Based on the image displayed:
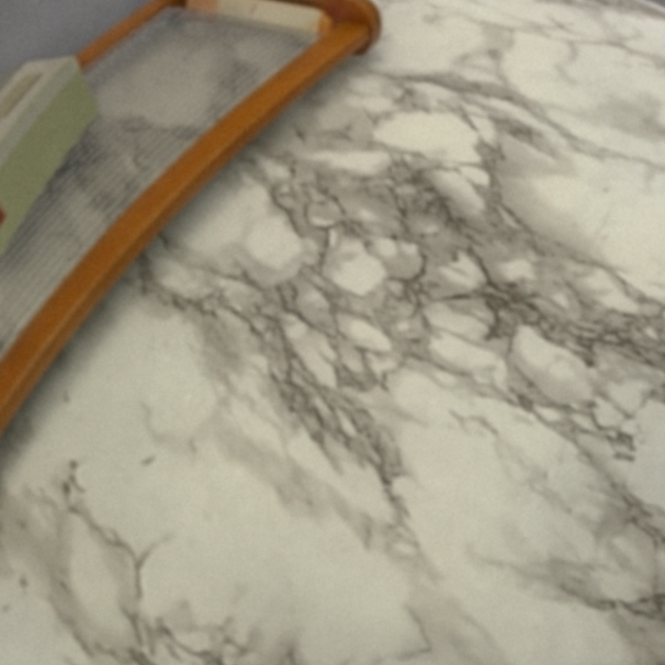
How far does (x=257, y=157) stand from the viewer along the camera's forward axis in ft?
0.987

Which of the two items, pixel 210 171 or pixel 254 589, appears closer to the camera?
pixel 254 589

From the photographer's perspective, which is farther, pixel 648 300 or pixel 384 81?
pixel 384 81

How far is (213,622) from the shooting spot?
18.5 centimetres

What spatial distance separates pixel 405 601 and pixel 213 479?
0.084 m

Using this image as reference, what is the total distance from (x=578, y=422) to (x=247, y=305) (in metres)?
0.145

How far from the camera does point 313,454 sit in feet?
0.697

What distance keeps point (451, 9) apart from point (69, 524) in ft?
1.279

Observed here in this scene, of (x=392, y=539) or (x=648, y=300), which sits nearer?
(x=392, y=539)

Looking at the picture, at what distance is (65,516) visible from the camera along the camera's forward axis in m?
0.213

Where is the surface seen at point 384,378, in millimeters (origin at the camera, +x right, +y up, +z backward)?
(20, -18, -225)

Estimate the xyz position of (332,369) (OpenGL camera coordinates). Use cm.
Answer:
(0.0, -1.5, -22.9)

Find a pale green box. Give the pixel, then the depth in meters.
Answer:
(17, 171), 0.263 meters

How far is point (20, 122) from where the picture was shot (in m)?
0.256

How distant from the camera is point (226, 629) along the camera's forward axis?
0.183 m

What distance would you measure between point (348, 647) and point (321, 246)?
168 mm

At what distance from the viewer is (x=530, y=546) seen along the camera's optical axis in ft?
0.602

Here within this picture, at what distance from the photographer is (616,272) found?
237 millimetres
